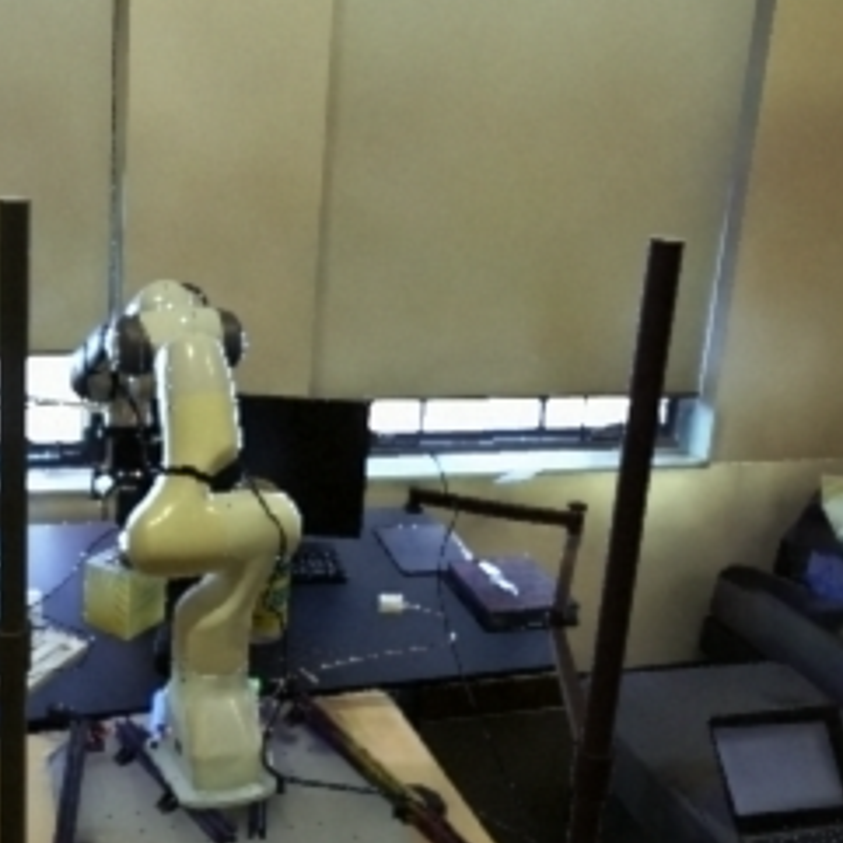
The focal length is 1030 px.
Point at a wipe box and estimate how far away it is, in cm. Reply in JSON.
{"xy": [120, 592], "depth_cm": 193.5}
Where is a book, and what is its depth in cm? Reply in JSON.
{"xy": [494, 610], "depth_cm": 205.5}
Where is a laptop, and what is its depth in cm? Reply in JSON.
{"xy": [816, 827], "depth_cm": 197.0}
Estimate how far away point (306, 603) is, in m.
2.135
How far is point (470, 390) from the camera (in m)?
2.861
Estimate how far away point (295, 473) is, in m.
2.230
